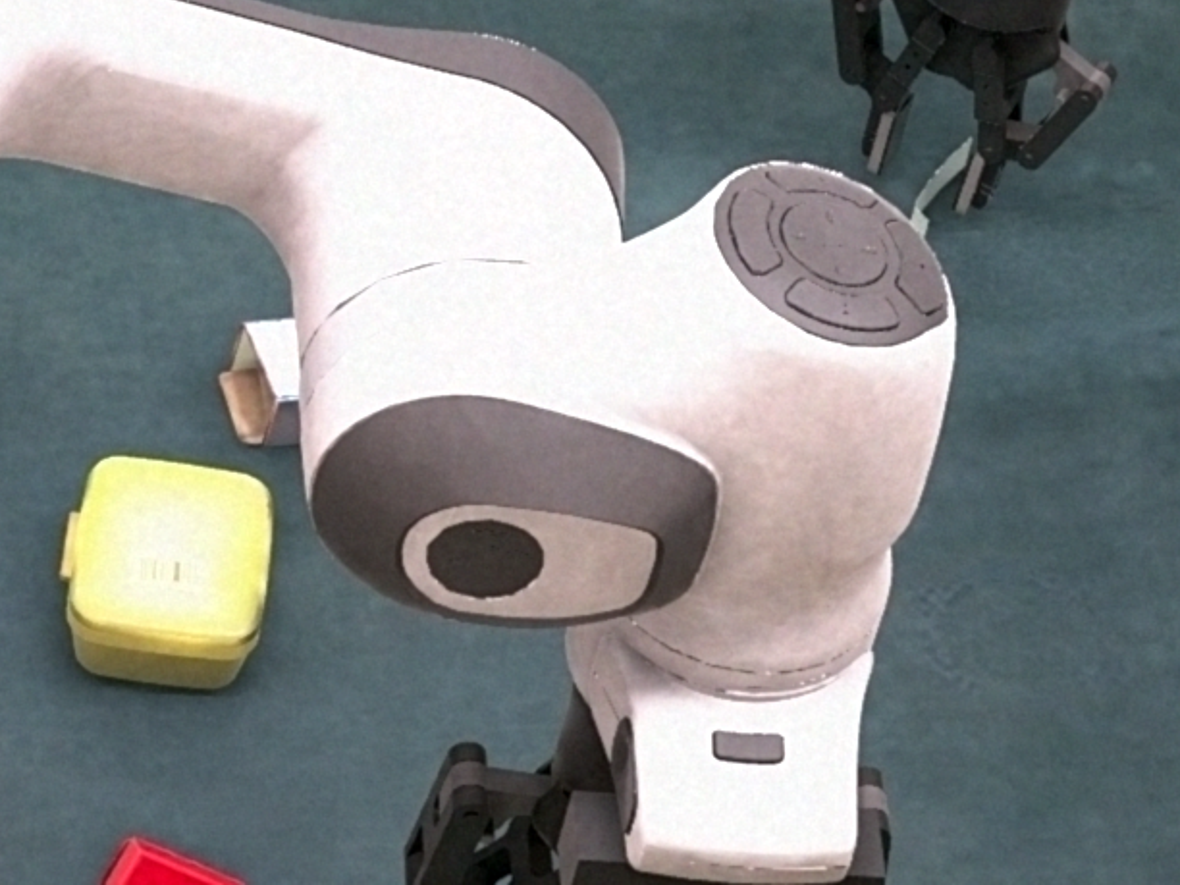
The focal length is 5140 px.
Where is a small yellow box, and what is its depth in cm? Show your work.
Location: (157, 546)
Opposite edges: (148, 682), (179, 464)
Size in the image = sqrt((179 - 148)^2 + (682 - 464)^2) = 220 px
Actual size: about 9.4 cm
Depth = focal length * actual size / size in the image = 5140 * 9.4 / 220 = 219.6 cm
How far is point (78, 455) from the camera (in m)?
2.17
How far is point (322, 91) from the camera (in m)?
1.46
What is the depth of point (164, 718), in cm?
207.6
